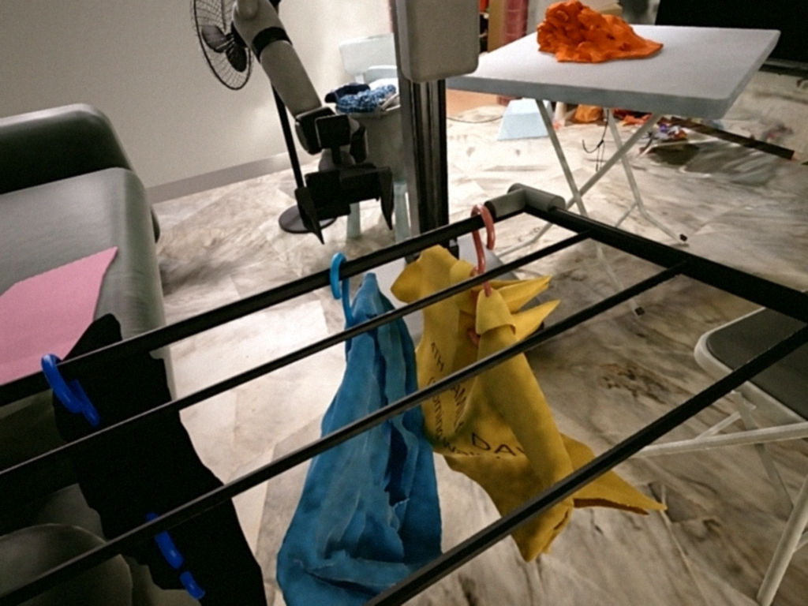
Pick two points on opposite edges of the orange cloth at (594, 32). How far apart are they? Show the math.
Real span ≈ 30.3 cm
Edges: (536, 29), (638, 35)
Span in pixels = √((638 − 536)² + (35 − 29)²) = 102 px
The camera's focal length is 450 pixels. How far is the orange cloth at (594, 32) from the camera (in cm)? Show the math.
Depth = focal length × real span ÷ span in pixels = 450 × 30.3 ÷ 102 = 133.7 cm
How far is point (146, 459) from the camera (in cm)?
38.4
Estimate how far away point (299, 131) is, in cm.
71.2
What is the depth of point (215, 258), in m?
2.067
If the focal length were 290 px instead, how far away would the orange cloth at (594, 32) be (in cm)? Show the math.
Depth = focal length × real span ÷ span in pixels = 290 × 30.3 ÷ 102 = 86.1 cm
